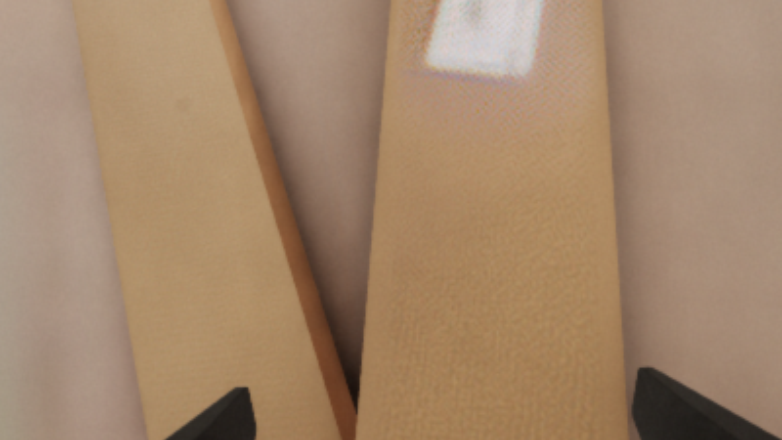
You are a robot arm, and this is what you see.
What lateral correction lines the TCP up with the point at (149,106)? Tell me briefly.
13.5 centimetres to the left.

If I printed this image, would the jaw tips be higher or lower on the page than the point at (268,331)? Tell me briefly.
In the image, the jaw tips appear lower than the point at (268,331).

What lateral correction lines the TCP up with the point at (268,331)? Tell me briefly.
6.4 centimetres to the left.

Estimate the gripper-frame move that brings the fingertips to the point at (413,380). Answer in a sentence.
Move 0.7 centimetres to the left, 2.5 centimetres down and 3.2 centimetres forward.

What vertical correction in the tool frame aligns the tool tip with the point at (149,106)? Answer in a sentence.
For the arm to point straight at the point at (149,106), its up/down shift in the gripper frame is 4.4 centimetres up.

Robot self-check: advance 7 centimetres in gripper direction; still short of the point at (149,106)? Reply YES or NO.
YES

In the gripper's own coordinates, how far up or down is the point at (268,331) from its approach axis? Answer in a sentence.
It's 3.1 centimetres down.

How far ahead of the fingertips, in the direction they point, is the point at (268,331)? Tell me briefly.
Still 6.4 centimetres.

